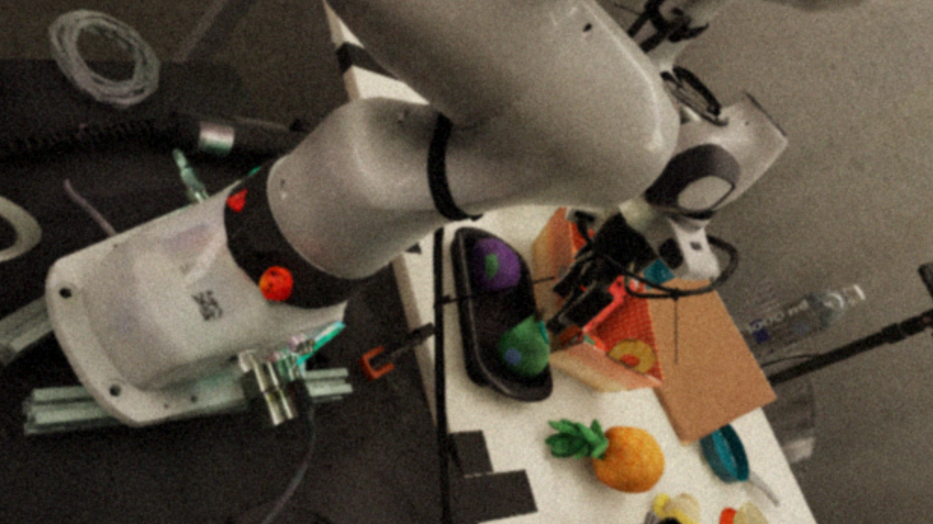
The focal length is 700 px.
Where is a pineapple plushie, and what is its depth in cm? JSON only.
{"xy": [639, 464], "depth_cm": 89.7}
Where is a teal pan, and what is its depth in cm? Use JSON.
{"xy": [727, 449], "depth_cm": 124.2}
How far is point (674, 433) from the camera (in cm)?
114.8
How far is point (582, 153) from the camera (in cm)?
41.0
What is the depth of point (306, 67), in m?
2.28
